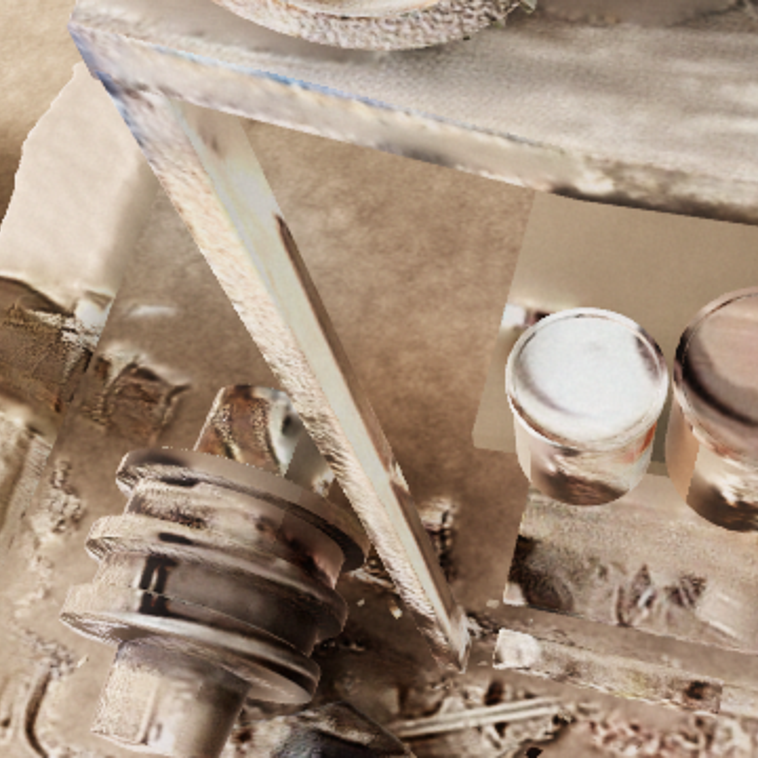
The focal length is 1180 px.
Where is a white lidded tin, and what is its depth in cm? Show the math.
Location: (592, 361)
Opposite edges: (514, 419), (667, 393)
Size in pixels = √((667 - 514)² + (419 - 393)²) = 155 px
Actual size ≈ 8.1 cm
Distance from the camera = focal length × actual size / size in pixels = 1180 × 8.1 / 155 = 61.7 cm
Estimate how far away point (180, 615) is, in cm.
97.4
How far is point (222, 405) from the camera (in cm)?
113.3
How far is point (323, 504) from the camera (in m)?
1.053
